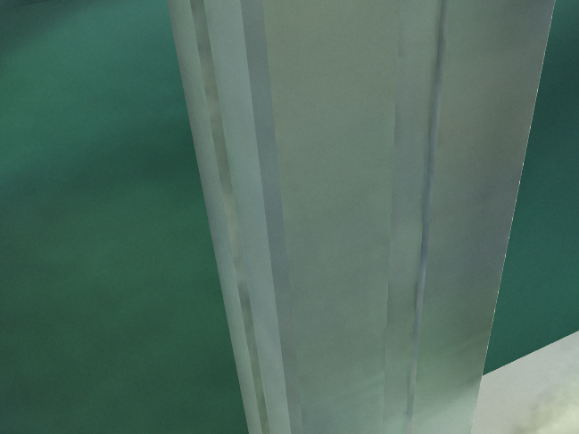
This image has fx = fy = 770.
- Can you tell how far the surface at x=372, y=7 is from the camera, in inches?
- I'd estimate 4.0 inches.
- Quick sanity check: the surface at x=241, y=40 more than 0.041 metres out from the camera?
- yes
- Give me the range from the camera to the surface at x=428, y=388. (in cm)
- That's 16.6 centimetres.
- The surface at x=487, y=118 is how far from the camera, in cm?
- Close to 12.3 centimetres.
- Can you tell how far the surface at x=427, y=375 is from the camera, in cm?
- Estimated at 16.3 centimetres.
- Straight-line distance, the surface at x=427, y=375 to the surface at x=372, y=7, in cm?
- My estimate is 8.9 centimetres.
